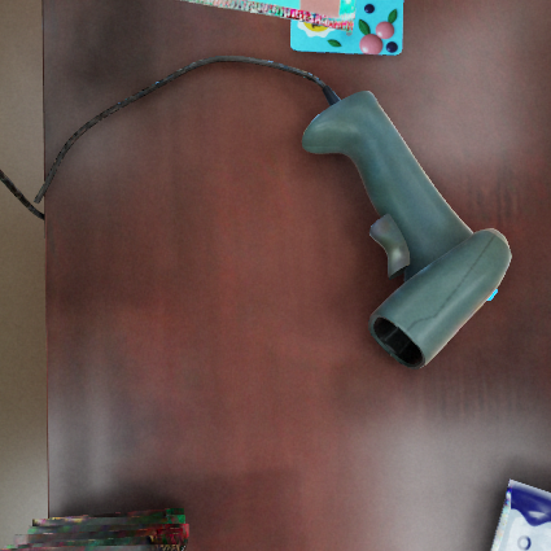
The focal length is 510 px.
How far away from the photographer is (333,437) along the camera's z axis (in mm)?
318

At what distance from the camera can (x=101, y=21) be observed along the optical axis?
377 millimetres

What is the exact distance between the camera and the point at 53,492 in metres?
0.304

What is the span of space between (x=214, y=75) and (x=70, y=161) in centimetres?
11.3

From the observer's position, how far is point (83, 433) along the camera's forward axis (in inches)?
12.31

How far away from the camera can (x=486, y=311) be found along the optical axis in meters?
0.340

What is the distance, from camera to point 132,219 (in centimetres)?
34.6

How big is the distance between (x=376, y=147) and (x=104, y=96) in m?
0.186

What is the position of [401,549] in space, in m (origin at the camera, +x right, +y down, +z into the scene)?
(0.078, 0.172, 0.303)

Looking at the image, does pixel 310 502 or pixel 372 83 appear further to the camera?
pixel 372 83

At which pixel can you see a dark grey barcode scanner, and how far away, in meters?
[446, 259], 0.285 meters

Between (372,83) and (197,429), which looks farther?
(372,83)

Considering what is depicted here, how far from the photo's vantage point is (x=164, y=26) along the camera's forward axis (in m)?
0.378

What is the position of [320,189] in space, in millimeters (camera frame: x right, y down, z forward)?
(29, -54, 355)

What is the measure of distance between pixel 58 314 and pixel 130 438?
0.093 meters

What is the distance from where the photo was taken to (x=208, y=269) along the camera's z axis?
340 mm

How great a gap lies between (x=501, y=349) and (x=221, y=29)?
0.286m
